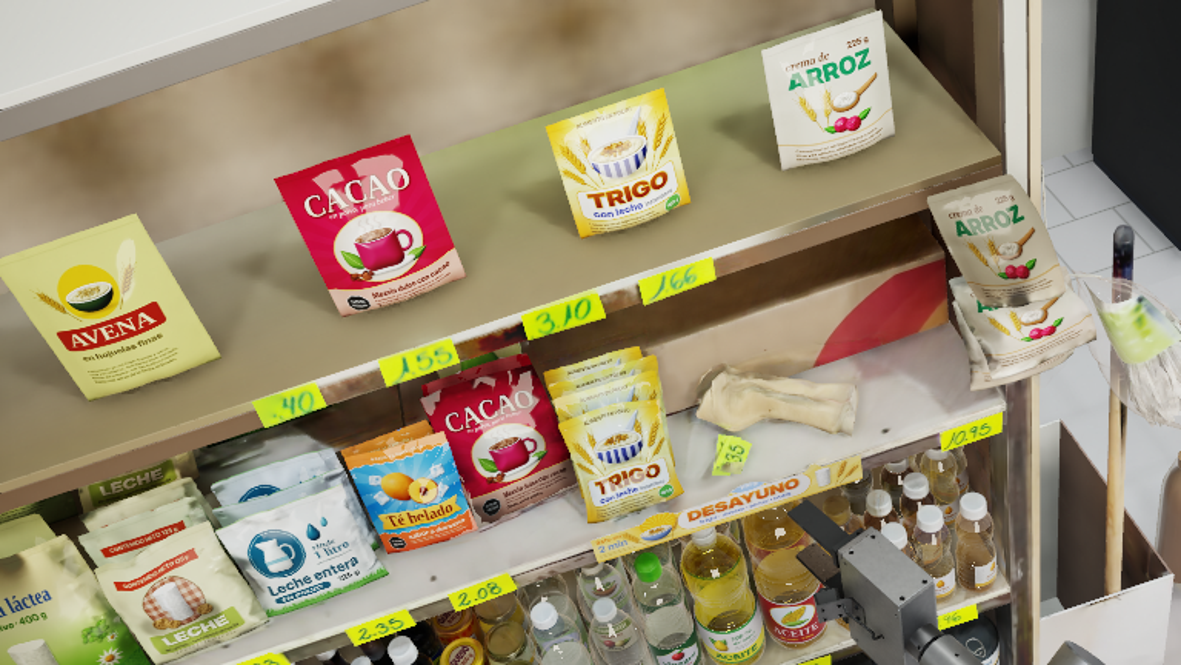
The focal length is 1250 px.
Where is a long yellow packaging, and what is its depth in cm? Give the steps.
Location: (643, 536)
Opposite edges: (593, 548), (860, 463)
Apparent span = sqrt((860 - 593)**2 + (548 - 463)**2) = 280 px
Physical span ~ 29.9 cm
Depth = focal length * physical span / apparent span = 1250 * 29.9 / 280 = 133.5 cm
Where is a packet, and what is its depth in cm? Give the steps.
Location: (622, 179)
Opposite edges: (604, 107), (640, 223)
Apparent span = sqrt((640 - 604)**2 + (223 - 107)**2) = 121 px
Physical span ~ 11.4 cm
Depth = focal length * physical span / apparent span = 1250 * 11.4 / 121 = 117.8 cm
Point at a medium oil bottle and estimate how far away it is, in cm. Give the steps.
Location: (741, 622)
Opposite edges: (693, 610), (753, 593)
Apparent span = sqrt((753 - 693)**2 + (610 - 593)**2) = 62 px
Physical span ~ 7.5 cm
Depth = focal length * physical span / apparent span = 1250 * 7.5 / 62 = 151.2 cm
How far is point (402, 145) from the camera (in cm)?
106.6
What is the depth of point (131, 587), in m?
1.290
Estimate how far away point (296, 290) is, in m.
1.214
